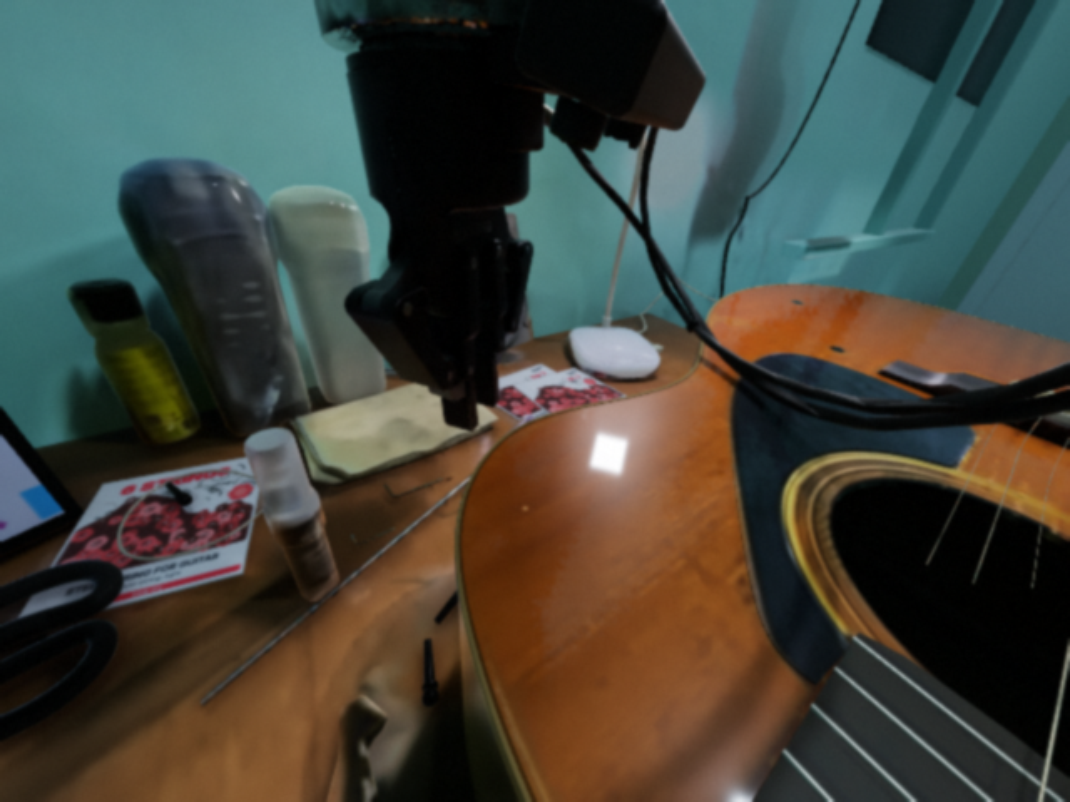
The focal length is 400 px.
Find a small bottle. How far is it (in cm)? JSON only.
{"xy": [154, 376], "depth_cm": 28.1}
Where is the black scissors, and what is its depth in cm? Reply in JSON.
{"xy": [94, 662], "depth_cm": 17.3}
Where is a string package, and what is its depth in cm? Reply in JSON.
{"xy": [134, 517], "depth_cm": 24.6}
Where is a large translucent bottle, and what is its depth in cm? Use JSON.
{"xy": [253, 356], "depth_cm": 29.1}
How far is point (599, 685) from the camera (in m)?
0.090
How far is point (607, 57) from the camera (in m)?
0.099
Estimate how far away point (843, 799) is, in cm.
7.6
